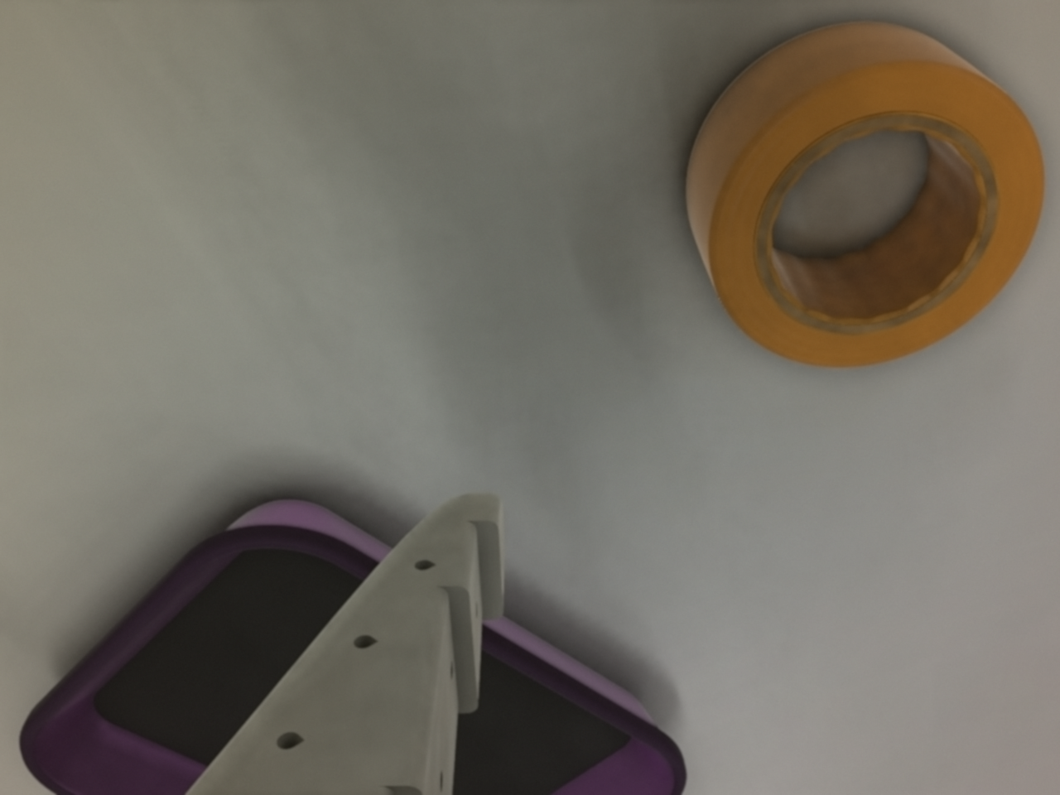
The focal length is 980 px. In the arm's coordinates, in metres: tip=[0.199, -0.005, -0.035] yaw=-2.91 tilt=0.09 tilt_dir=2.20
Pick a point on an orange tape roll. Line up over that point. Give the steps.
Orange tape roll: at (932, 278)
Going straight down, the gripper lands at: (591, 254)
Offset right in the picture ≈ 0.044 m
Offset up in the picture ≈ 0.003 m
Picture right, in the arm's axes = (cos(yaw), sin(yaw)) = (cos(-2.91), sin(-2.91)) = (-0.973, -0.230)
Picture up, in the arm's axes = (-sin(yaw), cos(yaw)) = (0.230, -0.973)
Move = offset right * picture right + offset up * picture up = 0.044 * (-0.973, -0.230) + 0.003 * (0.230, -0.973) = (-0.042, -0.013) m
Target = tip + move = (0.199, -0.005) + (-0.042, -0.013) = (0.157, -0.018) m
Length of the move = sqrt((-0.042)^2 + (-0.013)^2) = 0.044 m
Lined up already (within 0.02 m)? 0.044 >= 0.02, so no
